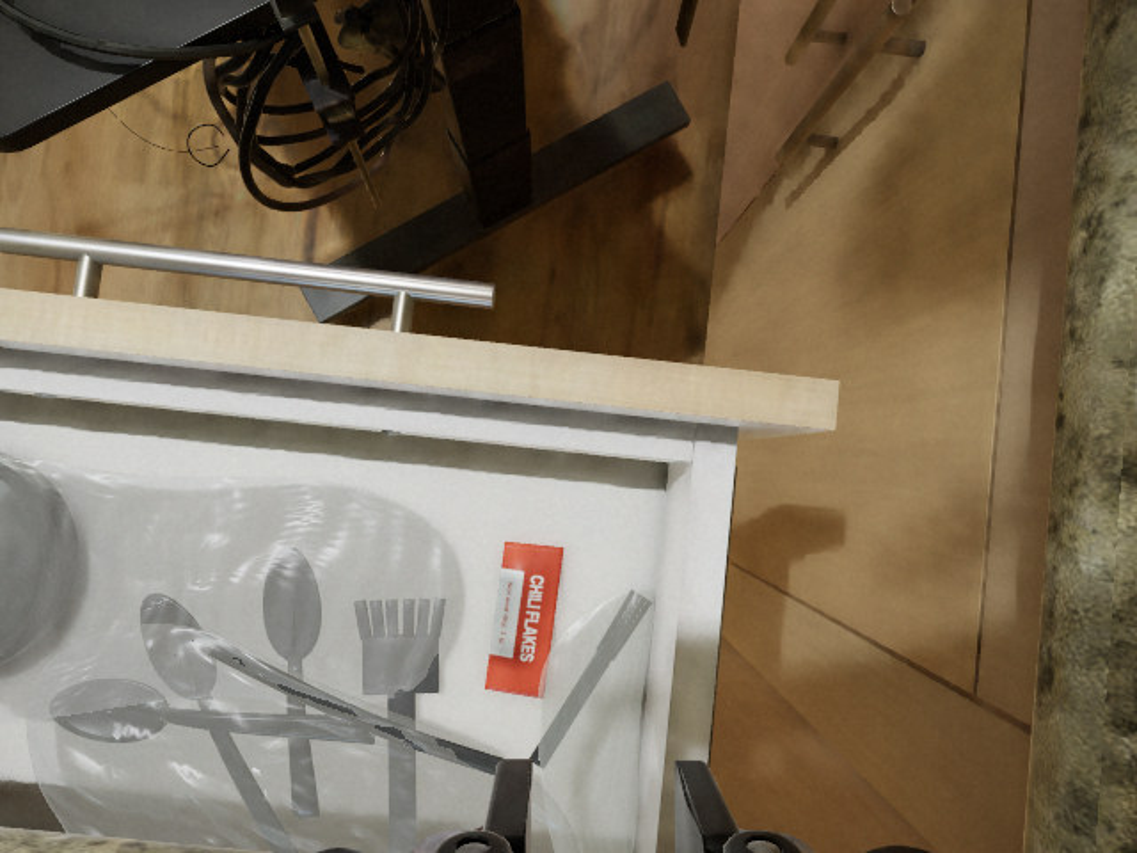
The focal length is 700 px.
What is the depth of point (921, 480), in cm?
37.7
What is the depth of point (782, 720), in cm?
48.6
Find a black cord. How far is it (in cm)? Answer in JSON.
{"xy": [150, 50], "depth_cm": 31.3}
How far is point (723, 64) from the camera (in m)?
1.09
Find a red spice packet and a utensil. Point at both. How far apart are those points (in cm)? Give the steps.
Red spice packet: pixel (521, 574), depth ≈ 32.2 cm
Utensil: pixel (613, 651), depth ≈ 31.9 cm
Difference in the image plane ≈ 5.4 cm
Depth difference = 32.2 - 31.9 = 0.3 cm
Distance = sqrt(difference in the image plane^2 + depth difference^2) = sqrt(5.4^2 + 0.3^2) = 5.4 cm
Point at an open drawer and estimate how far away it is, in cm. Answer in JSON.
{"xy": [315, 390], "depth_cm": 27.6}
